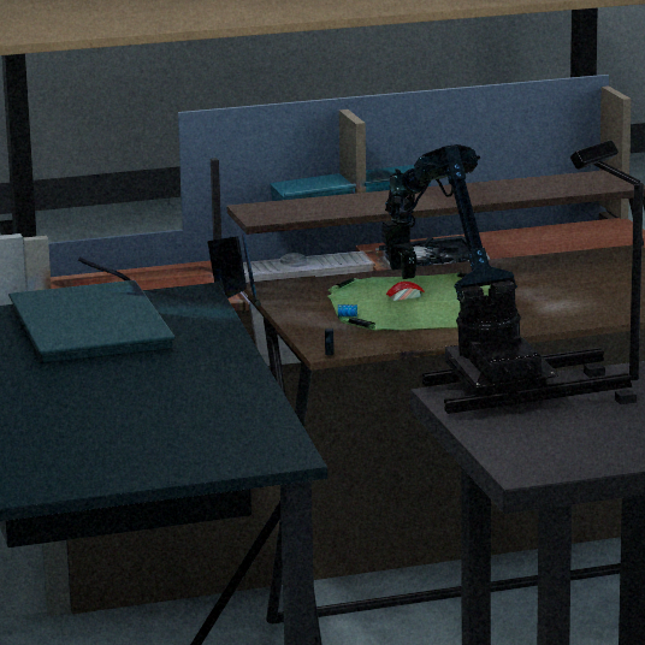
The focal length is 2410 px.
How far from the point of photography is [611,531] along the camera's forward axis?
525.3 cm

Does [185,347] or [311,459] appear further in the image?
[185,347]

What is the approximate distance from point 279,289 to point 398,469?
0.66 metres

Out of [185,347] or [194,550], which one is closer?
[185,347]

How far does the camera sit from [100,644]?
4821 mm

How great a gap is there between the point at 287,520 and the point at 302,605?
15.0cm

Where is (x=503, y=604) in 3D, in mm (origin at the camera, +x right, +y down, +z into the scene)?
(373, 581, 4956)

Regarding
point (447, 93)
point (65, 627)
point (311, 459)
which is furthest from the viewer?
point (447, 93)

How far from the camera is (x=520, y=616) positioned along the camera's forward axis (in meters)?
4.90

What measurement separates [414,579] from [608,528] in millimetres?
470

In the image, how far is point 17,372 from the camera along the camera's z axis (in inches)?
162.90

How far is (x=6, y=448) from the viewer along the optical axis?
3807 millimetres

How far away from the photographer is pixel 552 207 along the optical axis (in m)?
5.41

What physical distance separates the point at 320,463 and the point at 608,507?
5.400 feet

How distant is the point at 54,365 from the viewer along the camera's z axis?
4.17 m

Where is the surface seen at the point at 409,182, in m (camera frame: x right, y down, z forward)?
(0.157, -0.253, 4.350)

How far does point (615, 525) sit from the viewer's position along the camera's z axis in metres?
5.25

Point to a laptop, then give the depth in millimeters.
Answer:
[113, 318], 4320 millimeters
